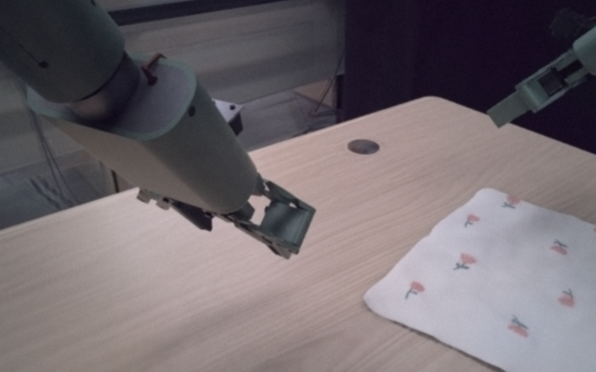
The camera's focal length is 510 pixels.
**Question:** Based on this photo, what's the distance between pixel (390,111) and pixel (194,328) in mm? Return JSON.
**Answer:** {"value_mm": 562}

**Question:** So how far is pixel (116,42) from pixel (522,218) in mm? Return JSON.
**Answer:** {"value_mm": 524}

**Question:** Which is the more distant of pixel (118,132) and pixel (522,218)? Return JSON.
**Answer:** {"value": "pixel (522,218)"}

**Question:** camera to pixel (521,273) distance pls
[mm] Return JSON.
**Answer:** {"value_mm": 519}

